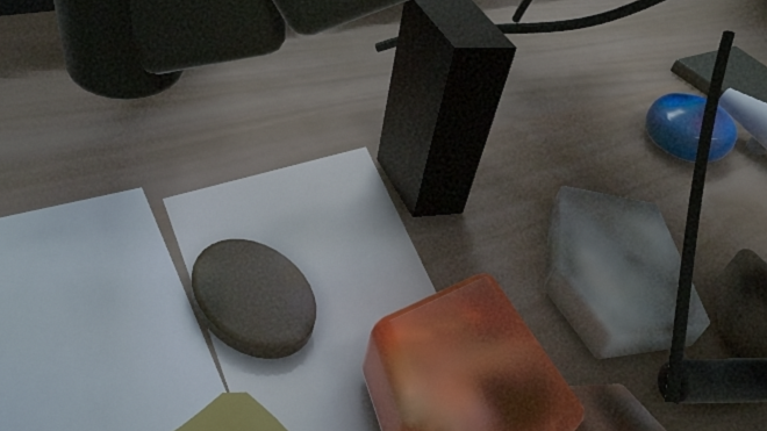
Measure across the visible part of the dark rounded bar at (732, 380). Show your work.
True size ≈ 2.4 cm
Opposite edges: (732, 357), (732, 403)
Size in the image = 403 - 357 = 46 px
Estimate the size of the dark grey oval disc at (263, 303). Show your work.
True size ≈ 7.2 cm
Opposite edges: (193, 268), (313, 329)
Size in the image = √((313 - 193)² + (329 - 268)²) = 135 px
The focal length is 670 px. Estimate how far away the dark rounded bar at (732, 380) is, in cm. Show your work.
Depth = focal length · true size / size in the image = 670 · 2.4 / 46 = 35.0 cm
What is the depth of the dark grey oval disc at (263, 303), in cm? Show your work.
Depth = focal length · true size / size in the image = 670 · 7.2 / 135 = 35.7 cm
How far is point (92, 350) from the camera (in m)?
0.325
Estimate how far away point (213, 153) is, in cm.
43.6
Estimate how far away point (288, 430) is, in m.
0.315
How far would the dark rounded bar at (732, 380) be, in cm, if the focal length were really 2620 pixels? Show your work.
Depth = focal length · true size / size in the image = 2620 · 2.4 / 46 = 136.7 cm
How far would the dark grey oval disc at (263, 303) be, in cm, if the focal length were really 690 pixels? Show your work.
Depth = focal length · true size / size in the image = 690 · 7.2 / 135 = 36.8 cm
